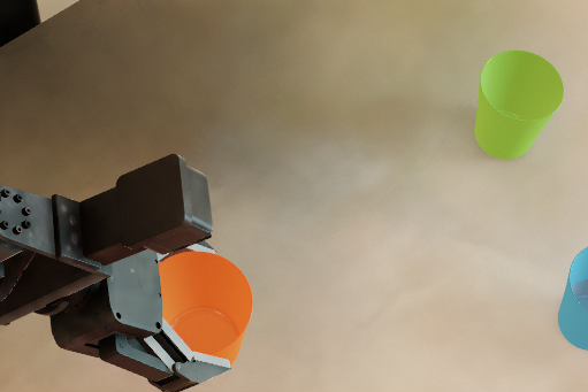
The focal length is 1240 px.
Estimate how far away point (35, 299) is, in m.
0.757
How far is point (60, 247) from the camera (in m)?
0.705
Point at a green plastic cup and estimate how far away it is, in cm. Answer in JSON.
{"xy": [524, 97], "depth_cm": 118.8}
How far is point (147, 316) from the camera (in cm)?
78.8
